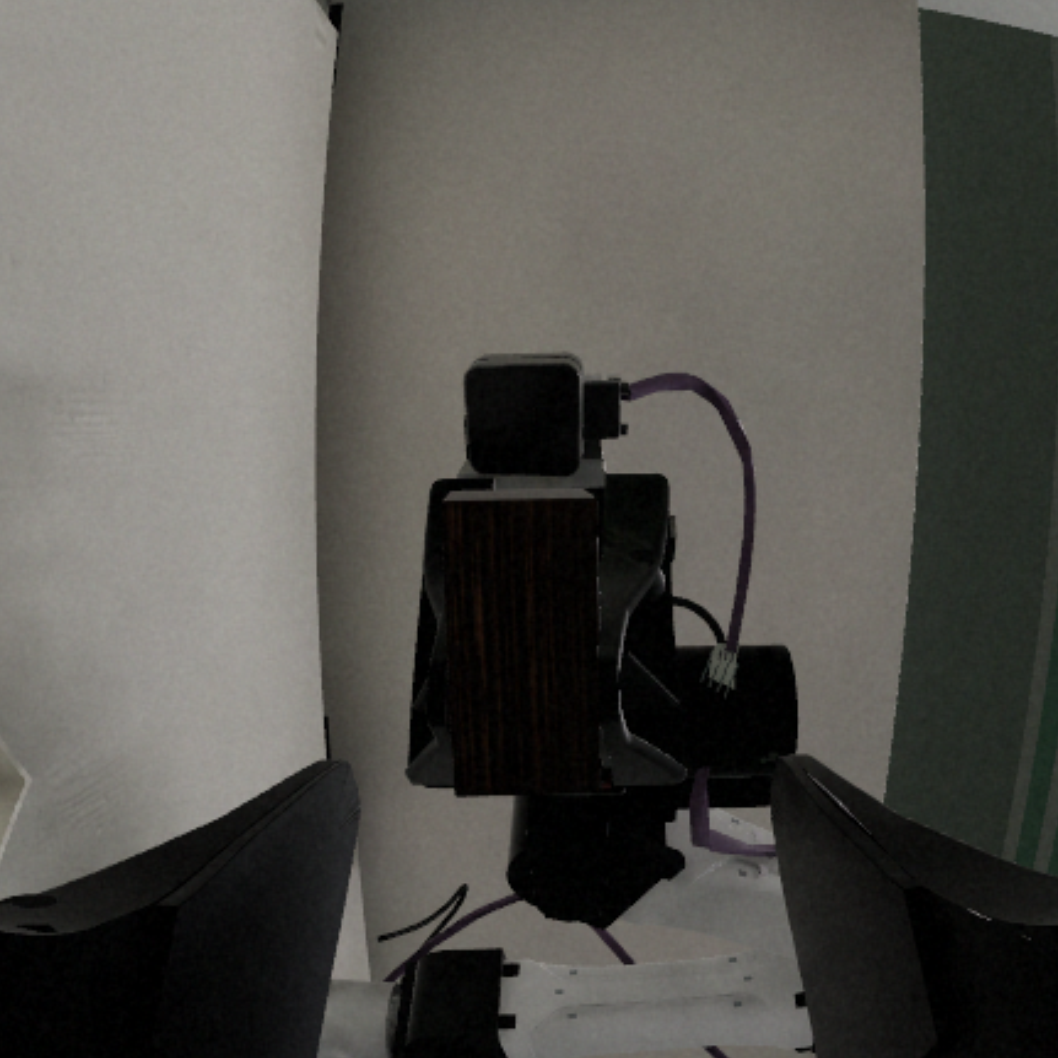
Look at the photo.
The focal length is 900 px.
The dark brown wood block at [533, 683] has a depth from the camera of 171 mm.
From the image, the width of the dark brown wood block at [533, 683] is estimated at 29 mm.
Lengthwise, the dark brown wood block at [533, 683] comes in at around 60 mm.
